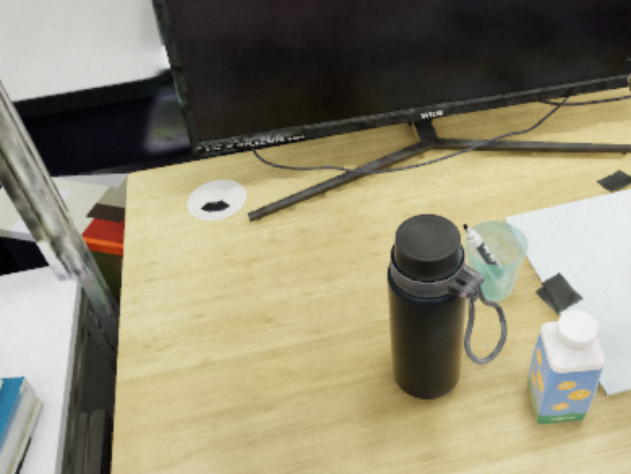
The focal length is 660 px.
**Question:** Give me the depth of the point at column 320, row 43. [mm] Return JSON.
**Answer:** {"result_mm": 936}

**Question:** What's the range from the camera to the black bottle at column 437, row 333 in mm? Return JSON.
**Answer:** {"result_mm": 672}

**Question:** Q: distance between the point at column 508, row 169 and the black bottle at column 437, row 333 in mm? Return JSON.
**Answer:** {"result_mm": 442}

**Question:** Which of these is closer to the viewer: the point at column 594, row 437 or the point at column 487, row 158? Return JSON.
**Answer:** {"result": "point at column 594, row 437"}

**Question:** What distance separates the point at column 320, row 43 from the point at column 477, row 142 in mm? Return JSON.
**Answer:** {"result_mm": 304}

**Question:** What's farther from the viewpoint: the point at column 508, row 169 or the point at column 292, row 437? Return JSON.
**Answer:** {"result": "point at column 508, row 169"}

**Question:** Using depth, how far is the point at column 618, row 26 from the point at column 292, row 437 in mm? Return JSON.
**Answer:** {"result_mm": 760}

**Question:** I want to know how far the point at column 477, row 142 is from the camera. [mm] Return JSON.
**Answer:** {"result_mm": 1048}

